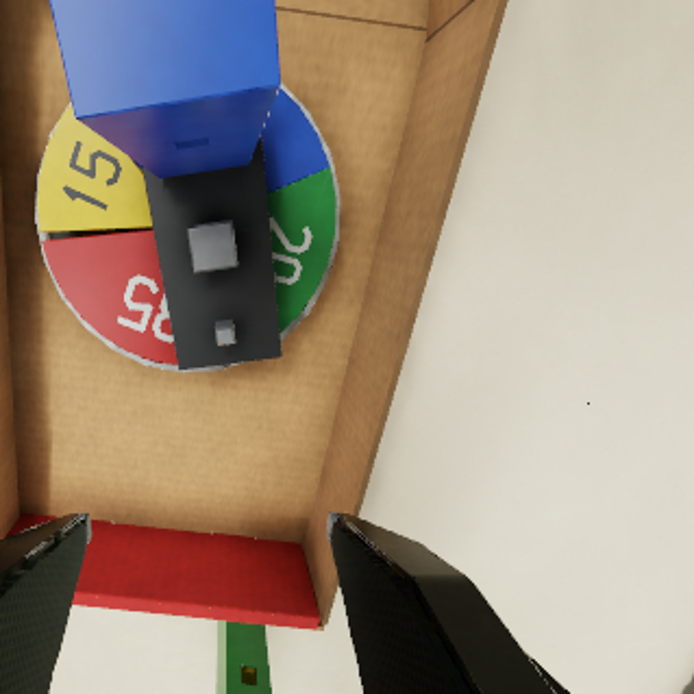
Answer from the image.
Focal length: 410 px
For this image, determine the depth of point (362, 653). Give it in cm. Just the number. 6.2
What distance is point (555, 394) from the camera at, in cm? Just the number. 23.5
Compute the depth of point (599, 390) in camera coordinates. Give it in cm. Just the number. 24.0
